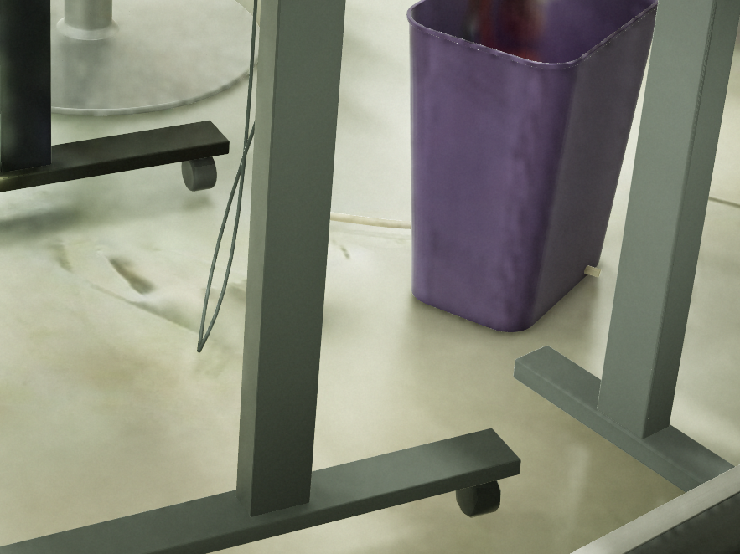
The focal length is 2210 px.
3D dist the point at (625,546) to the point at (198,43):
1.47 m
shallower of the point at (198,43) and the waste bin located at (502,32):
the waste bin located at (502,32)
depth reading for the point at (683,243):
2.53 m
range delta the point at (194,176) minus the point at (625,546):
0.76 m
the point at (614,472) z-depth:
2.65 m
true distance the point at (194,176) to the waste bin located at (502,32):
0.48 m
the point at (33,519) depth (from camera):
2.50 m
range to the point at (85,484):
2.56 m
